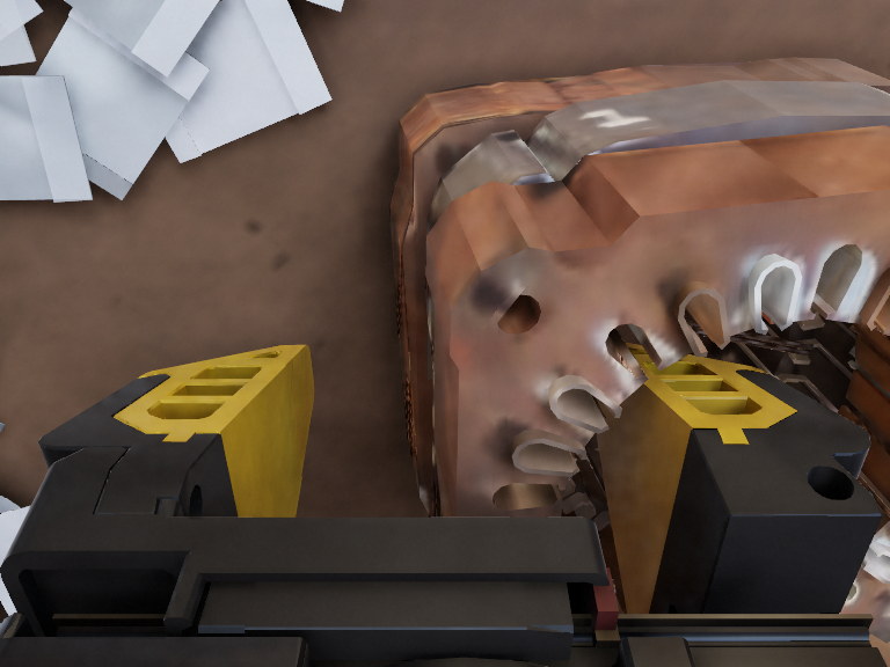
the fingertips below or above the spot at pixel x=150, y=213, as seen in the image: Below.
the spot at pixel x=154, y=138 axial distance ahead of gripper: 14 mm.
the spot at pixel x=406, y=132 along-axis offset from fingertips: 16 mm.
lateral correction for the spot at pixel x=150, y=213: Left.
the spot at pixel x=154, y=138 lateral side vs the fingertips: Left.
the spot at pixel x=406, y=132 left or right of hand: Left.
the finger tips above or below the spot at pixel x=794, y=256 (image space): Below.
